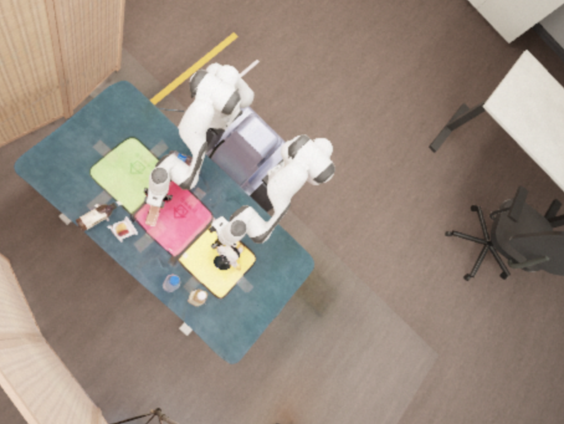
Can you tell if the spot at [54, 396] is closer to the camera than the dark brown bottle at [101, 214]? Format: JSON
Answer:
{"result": true}
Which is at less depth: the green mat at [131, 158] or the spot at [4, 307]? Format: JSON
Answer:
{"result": "spot at [4, 307]"}
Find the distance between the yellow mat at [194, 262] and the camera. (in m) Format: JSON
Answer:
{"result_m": 2.33}
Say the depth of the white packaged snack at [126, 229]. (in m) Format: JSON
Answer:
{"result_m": 2.24}
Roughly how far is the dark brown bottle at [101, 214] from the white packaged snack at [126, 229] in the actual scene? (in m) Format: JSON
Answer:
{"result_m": 0.13}
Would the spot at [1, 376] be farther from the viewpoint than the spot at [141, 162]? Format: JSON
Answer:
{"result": false}
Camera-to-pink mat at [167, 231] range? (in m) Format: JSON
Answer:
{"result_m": 2.32}
